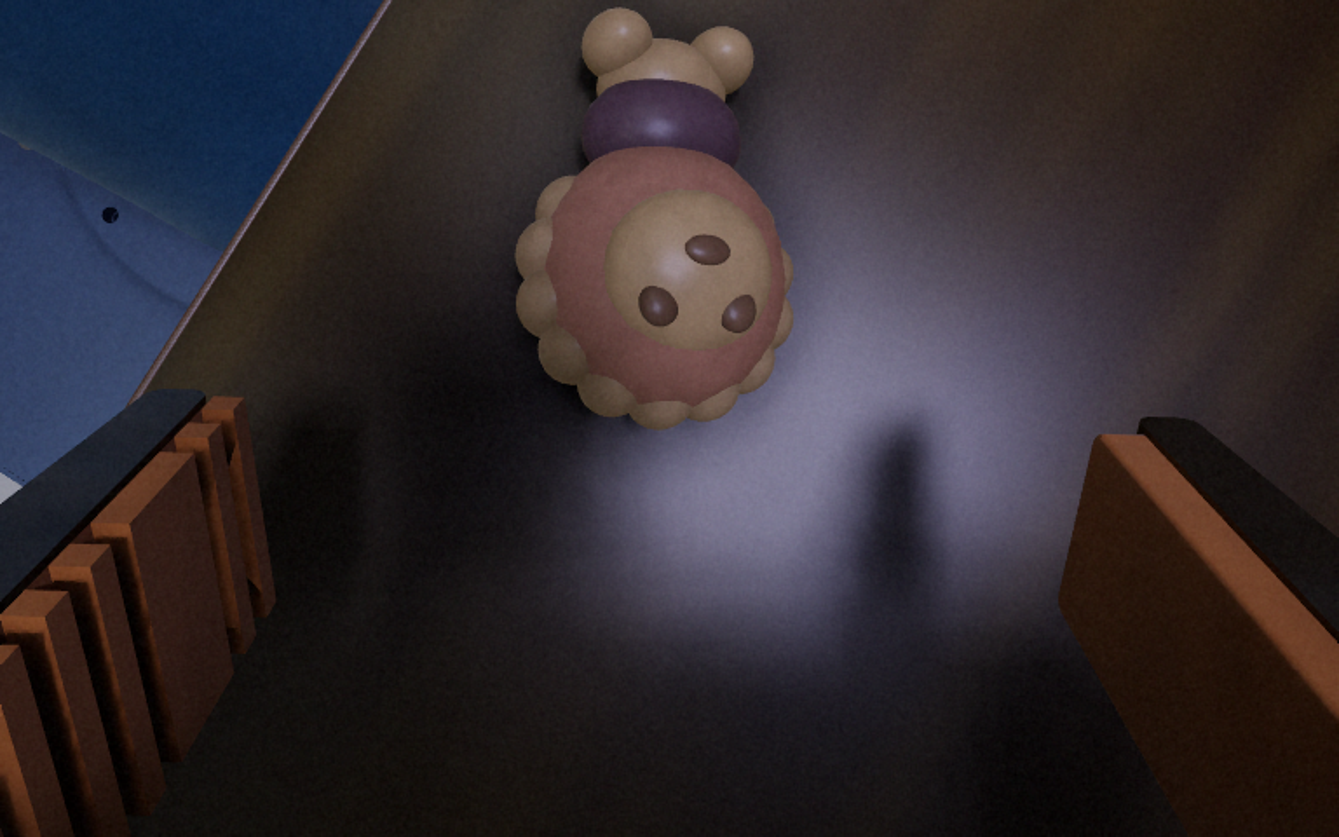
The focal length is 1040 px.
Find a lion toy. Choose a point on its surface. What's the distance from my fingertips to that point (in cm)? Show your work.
Where the fingertips would meet: pixel (671, 508), depth ≈ 7.3 cm
Lion toy: pixel (675, 335), depth ≈ 9.7 cm
Ahead = object depth − fingertip depth = 9.7 − 7.3 = 2.4 cm
Right of the fingertips ≈ 0.0 cm
Down from the fingertips ≈ -1.4 cm
Straight-line distance = √(ahead² + right² + down²) = √(2.4² + 0.0² + (-1.4)²) = 2.8 cm
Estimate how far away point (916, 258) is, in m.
0.118
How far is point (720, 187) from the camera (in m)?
0.101
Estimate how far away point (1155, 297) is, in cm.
11.8
